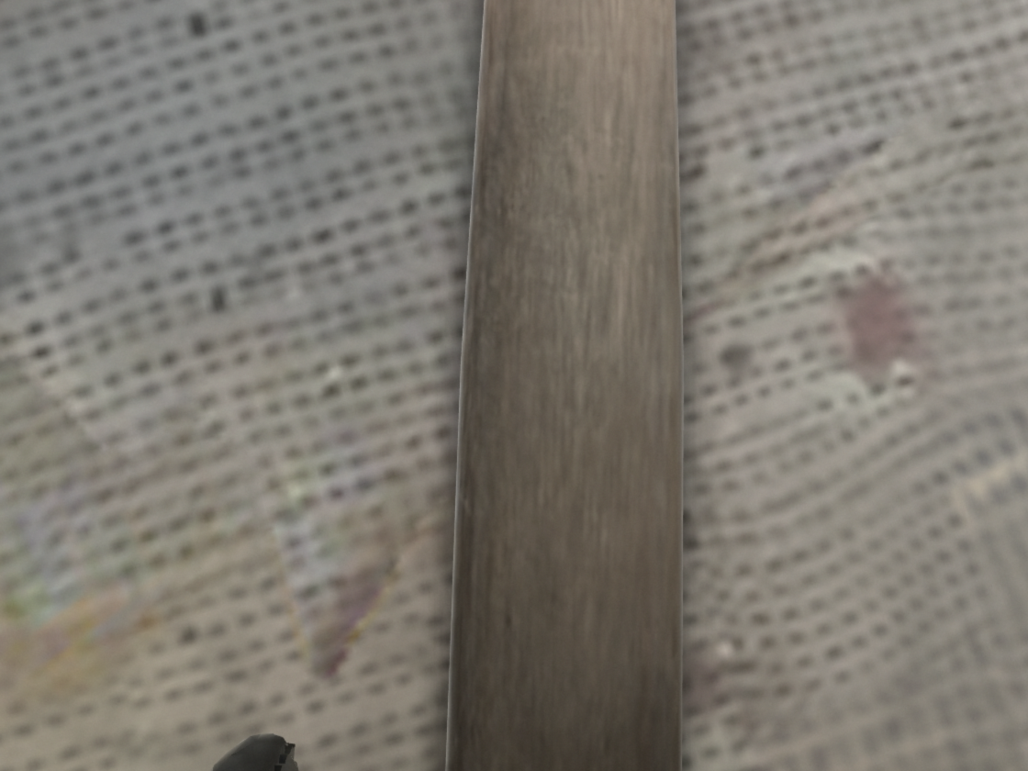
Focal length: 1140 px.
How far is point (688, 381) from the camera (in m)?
0.19
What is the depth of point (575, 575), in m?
0.16
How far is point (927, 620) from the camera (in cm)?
18.7
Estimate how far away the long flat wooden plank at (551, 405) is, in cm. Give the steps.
Actual size ~ 3.2 cm
Endpoints: (458, 405), (683, 406)
Size in pixels = sqrt((683 - 458)**2 + (406 - 405)**2) = 225 px
Distance = focal length * actual size / size in pixels = 1140 * 3.2 / 225 = 16.2 cm
